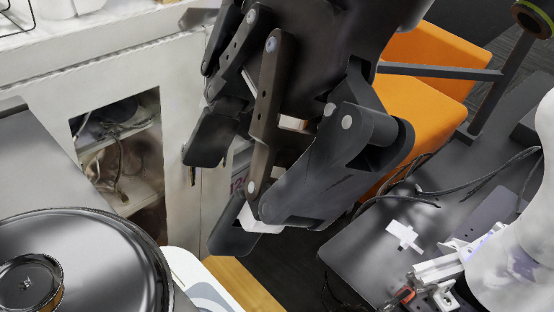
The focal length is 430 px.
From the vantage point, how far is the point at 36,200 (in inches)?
9.85

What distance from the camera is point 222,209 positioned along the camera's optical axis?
1.378m

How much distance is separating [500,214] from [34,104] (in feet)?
3.147

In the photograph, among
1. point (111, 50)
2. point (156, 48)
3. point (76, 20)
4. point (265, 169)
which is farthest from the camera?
point (156, 48)

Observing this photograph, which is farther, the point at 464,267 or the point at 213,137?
the point at 464,267

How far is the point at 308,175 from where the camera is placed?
0.467 feet

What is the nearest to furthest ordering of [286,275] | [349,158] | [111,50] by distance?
[349,158], [111,50], [286,275]

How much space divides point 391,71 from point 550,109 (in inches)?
17.48

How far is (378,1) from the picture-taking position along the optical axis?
138 mm

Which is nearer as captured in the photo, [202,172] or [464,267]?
[464,267]

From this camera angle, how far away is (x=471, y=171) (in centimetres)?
107.1

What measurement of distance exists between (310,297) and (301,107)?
1.501 meters

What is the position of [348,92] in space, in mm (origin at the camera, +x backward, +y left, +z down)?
(-140, -23, -21)

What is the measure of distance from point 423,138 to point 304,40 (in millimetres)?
1668

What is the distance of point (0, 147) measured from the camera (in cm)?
27.6

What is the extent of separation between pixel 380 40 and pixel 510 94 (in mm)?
1413

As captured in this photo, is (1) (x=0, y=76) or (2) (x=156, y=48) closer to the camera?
(1) (x=0, y=76)

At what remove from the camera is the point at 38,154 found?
0.276 metres

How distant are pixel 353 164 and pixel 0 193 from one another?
21.7cm

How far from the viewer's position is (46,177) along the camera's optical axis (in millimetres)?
263

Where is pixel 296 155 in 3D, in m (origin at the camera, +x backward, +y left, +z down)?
(-0.179, -0.008, 0.000)

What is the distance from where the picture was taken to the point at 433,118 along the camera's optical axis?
1804 mm

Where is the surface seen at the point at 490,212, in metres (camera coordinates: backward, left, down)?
(-0.960, -0.479, 0.127)
